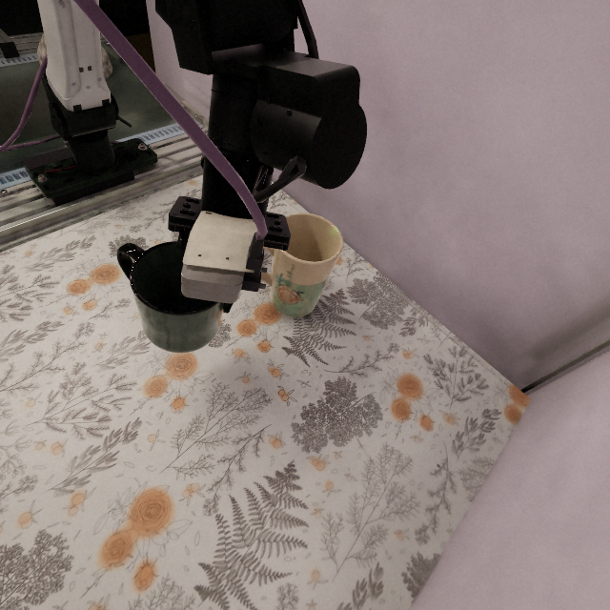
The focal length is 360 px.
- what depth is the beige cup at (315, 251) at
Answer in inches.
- 21.2 inches
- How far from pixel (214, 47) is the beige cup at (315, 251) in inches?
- 12.9 inches
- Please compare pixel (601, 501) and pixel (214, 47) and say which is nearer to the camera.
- Pixel (214, 47)
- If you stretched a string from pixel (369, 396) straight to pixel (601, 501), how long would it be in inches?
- 10.7 inches
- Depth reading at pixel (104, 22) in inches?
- 4.7 inches
